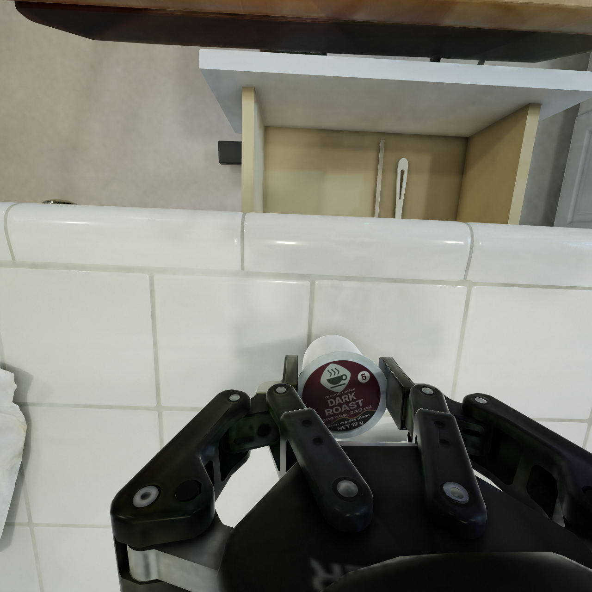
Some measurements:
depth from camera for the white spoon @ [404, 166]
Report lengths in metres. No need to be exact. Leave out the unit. 0.37
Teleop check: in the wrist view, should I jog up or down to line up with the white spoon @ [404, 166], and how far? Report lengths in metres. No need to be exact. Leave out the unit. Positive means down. -0.16
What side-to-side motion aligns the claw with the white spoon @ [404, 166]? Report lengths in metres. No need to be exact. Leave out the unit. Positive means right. 0.11
